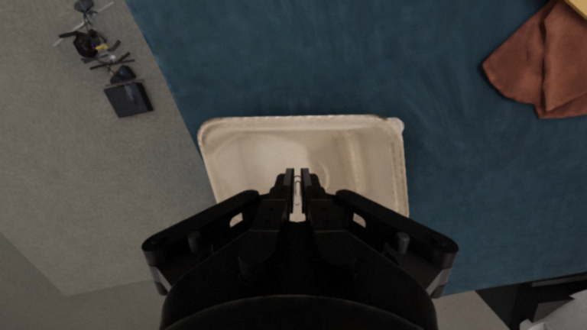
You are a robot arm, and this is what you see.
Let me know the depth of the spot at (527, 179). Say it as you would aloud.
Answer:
two hundred twenty-six millimetres
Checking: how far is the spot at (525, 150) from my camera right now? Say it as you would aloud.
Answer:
two hundred fourteen millimetres
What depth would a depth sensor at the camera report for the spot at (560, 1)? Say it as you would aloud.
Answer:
one hundred fifty-nine millimetres
